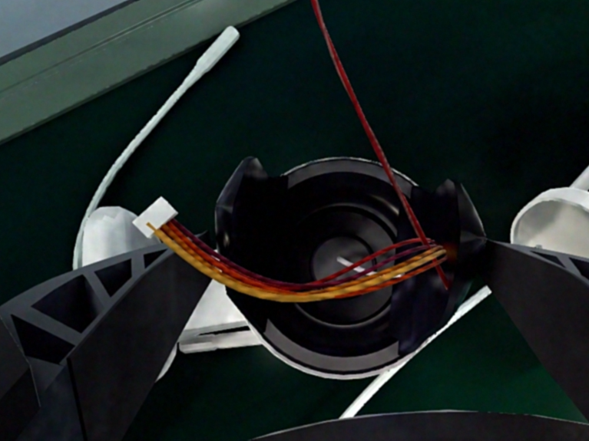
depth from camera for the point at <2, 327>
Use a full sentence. Looking through the camera, the point at <2, 327> is about 72 millimeters away.
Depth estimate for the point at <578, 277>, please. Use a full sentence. The distance between the camera and the point at <578, 277> comes out to 96 millimeters.
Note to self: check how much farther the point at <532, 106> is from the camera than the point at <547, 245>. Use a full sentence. Compared with the point at <547, 245>, the point at <532, 106> is farther from the lens by 48 millimeters.
